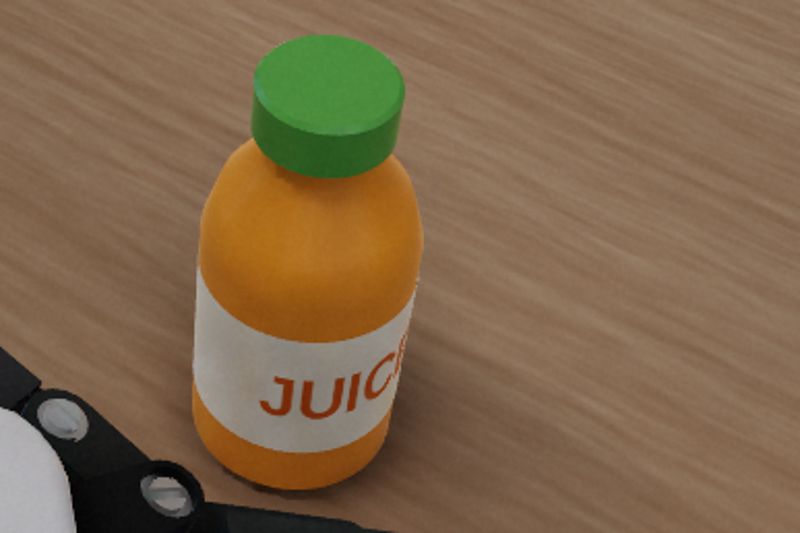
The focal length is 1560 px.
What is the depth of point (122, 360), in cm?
34.5
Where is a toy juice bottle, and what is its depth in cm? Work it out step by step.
Position in the image: (269, 222)
Opposite edges: (198, 254), (419, 270)
Size in the image = √((419 - 198)² + (270 - 254)²) = 222 px
Actual size ≈ 4.1 cm
Distance from the camera = focal length · actual size / size in the image = 1560 · 4.1 / 222 = 28.8 cm
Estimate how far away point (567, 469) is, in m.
0.327
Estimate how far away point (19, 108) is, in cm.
40.2
